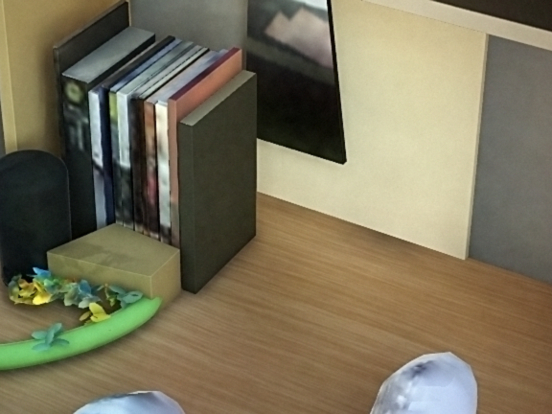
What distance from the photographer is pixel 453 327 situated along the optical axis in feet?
6.126

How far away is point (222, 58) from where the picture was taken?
1.853 m

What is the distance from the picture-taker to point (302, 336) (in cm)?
184.8

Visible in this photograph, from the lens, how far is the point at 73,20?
6.384 feet

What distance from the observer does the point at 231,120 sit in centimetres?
185.8

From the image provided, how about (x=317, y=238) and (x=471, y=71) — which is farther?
(x=317, y=238)

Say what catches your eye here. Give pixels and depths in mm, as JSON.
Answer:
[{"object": "tan box", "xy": [126, 254], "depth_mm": 1872}, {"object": "green wreath", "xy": [132, 311], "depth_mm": 1837}, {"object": "black speaker", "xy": [41, 184], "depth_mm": 1832}, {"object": "dark grey book", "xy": [213, 135], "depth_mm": 1828}]

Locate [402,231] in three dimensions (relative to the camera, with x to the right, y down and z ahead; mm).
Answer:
(166, 32, 2012)

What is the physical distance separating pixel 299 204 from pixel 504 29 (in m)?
0.658

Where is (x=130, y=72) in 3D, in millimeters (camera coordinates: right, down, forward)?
(-176, -164, 1854)

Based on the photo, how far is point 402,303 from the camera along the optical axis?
6.250 ft

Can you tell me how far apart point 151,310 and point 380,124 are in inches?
14.85

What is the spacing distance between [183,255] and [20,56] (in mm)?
315

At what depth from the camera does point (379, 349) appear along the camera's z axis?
6.006 feet

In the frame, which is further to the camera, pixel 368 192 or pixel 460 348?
pixel 368 192

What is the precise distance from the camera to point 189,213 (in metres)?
1.847

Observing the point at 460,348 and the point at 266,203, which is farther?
the point at 266,203

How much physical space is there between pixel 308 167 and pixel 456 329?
0.321 metres
